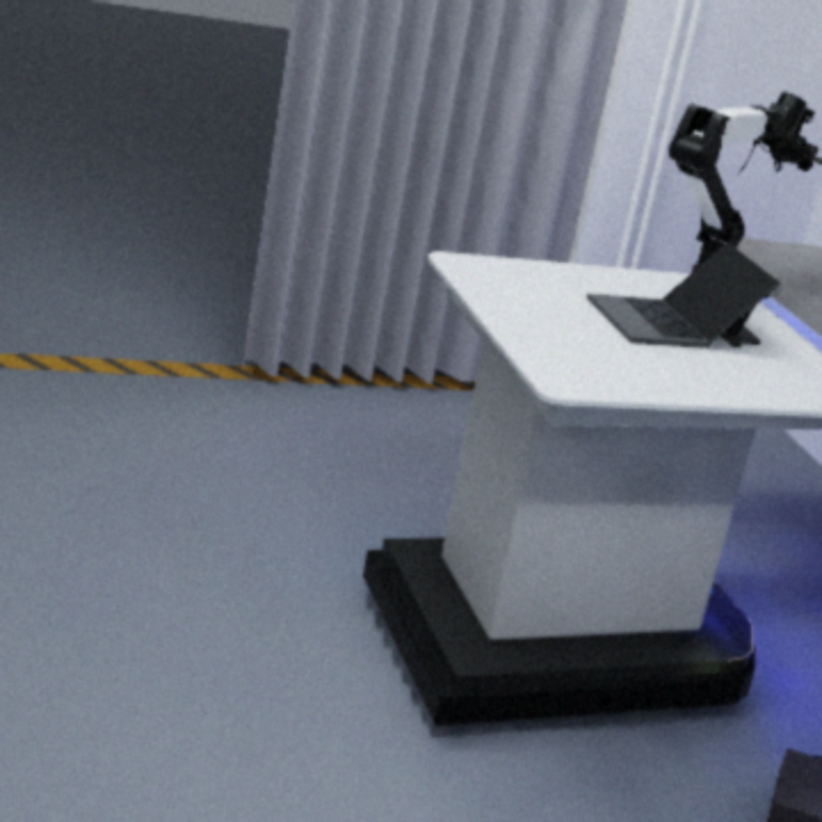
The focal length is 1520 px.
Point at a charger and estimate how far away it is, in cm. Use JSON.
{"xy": [800, 791], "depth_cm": 285.6}
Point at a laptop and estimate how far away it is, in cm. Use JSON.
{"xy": [729, 297], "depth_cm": 295.8}
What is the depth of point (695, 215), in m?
4.443
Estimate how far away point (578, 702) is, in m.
2.939
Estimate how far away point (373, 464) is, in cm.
386.1
